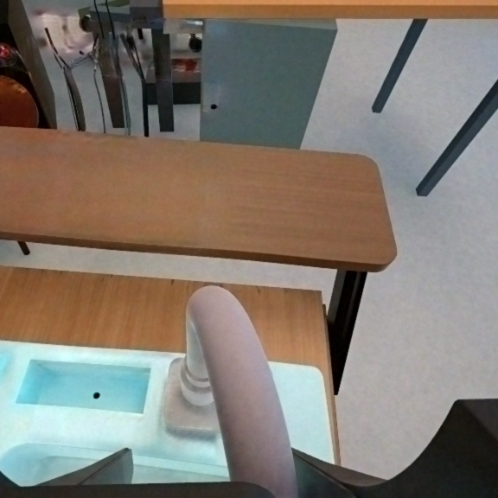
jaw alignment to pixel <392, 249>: Right: 17.2cm; up: 0.3cm.
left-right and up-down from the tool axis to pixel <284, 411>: Right: 5.9cm; down: 8.1cm.
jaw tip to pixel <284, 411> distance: 14.2cm.
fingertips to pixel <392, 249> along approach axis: 20.3cm.
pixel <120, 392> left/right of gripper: Left.
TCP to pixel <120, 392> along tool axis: 13.9cm.
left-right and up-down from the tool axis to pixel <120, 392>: Left: 6.8cm; down: 9.7cm.
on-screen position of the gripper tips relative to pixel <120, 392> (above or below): Below.
